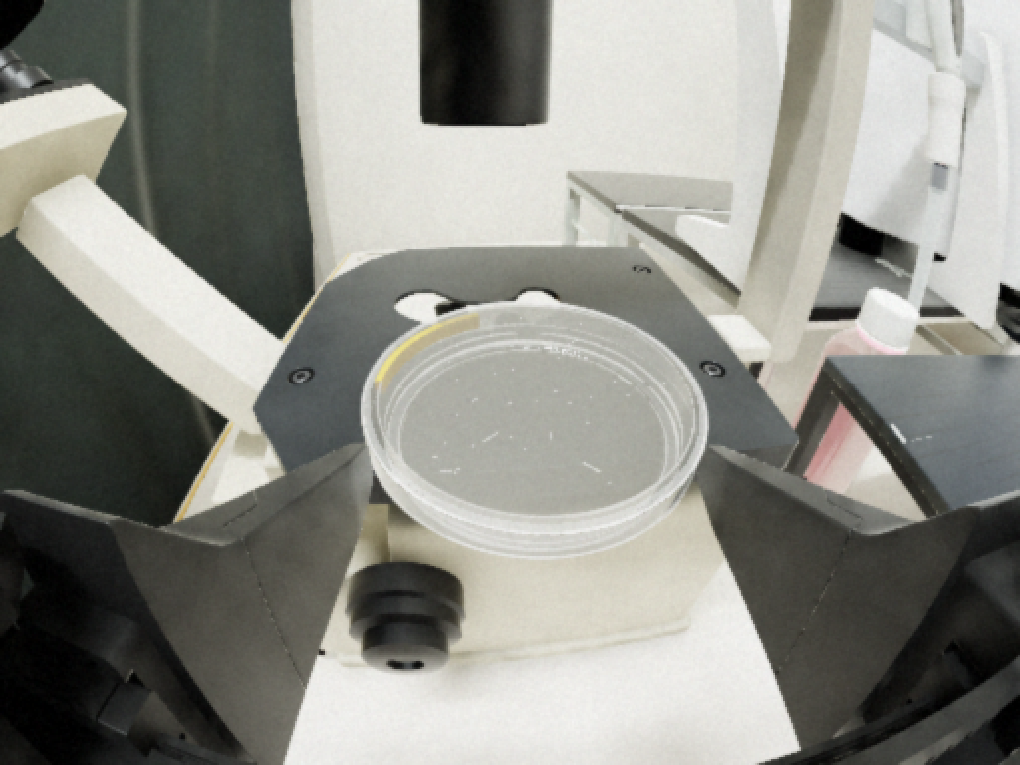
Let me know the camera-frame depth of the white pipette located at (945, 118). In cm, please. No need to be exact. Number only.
17
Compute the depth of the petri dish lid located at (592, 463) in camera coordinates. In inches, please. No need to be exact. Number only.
4
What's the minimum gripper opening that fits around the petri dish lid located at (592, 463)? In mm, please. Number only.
85
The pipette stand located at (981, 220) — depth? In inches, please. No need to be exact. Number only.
9
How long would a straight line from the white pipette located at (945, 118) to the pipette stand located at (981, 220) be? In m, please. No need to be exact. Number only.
0.15
